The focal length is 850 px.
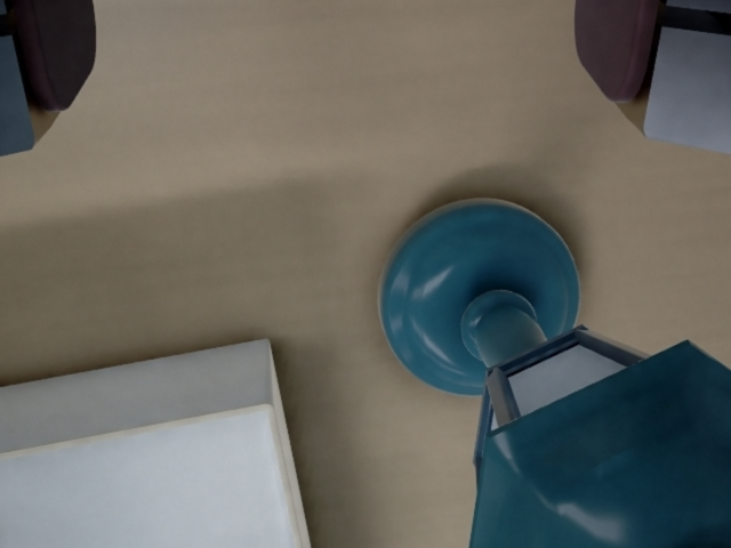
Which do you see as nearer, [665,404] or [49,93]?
[49,93]

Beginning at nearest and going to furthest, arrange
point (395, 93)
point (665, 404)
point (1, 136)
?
point (1, 136) < point (665, 404) < point (395, 93)

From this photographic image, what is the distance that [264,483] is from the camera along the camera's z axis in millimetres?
342

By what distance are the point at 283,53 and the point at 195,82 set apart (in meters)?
0.033

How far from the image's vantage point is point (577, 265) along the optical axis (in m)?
0.336

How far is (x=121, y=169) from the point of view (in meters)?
0.305

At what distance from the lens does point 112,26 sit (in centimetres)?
29.0

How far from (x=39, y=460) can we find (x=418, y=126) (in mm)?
193

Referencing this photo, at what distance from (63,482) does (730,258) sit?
27.9 centimetres

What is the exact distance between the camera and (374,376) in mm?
341

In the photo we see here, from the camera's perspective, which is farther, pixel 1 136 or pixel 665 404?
pixel 665 404

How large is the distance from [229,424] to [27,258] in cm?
9.7

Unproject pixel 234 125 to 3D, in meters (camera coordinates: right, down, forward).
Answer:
(-0.047, -0.053, 0.305)

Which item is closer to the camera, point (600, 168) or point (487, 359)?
point (487, 359)

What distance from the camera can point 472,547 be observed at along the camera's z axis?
7.09 inches

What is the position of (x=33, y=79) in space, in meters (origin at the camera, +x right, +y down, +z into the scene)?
(-0.043, -0.025, 0.111)

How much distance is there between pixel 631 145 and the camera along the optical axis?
0.324 meters

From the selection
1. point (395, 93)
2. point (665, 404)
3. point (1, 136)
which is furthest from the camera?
point (395, 93)

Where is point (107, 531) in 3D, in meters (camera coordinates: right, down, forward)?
(-0.103, 0.103, 0.341)

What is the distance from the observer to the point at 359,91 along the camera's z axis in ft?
1.005

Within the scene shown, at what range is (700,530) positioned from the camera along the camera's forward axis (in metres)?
0.160

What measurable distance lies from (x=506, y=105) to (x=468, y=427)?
0.132 meters
